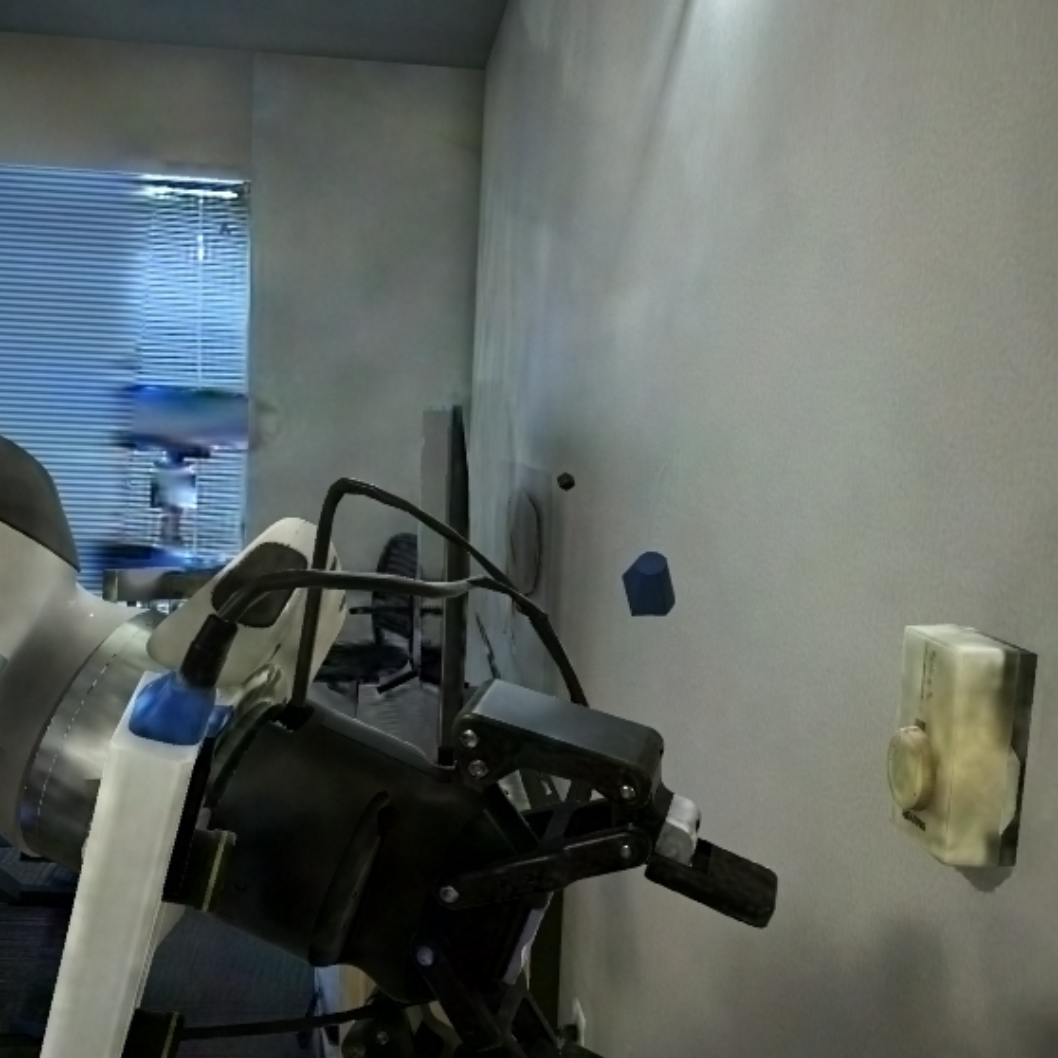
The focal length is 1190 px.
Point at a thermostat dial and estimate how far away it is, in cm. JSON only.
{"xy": [901, 751], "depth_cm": 64.3}
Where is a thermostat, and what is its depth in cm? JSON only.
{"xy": [985, 740], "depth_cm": 60.4}
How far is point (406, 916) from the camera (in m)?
0.373
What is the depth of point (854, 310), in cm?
84.8
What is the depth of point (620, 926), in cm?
155.1
